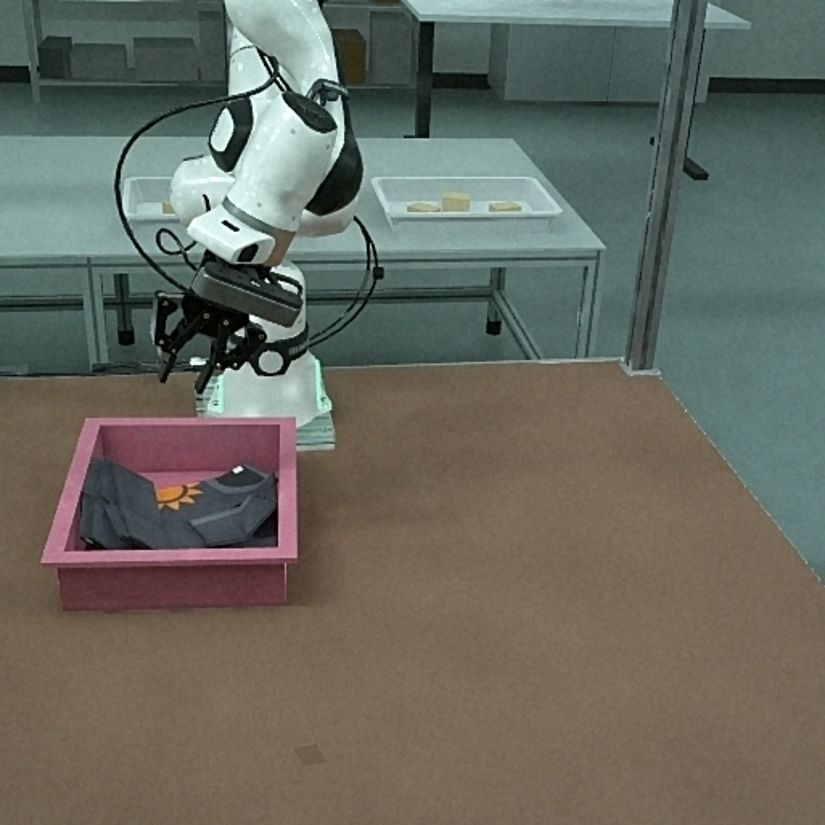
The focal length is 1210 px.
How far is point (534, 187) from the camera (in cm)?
315.8
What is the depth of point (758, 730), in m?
1.313
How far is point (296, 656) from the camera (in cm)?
137.6
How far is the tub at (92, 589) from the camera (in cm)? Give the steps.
True span: about 28.8 cm
Opposite edges: (54, 515), (297, 512)
Apparent span = sqrt((297 - 54)^2 + (515 - 512)^2) = 243 px
Depth = focal length * true span / apparent span = 1210 * 28.8 / 243 = 143.4 cm
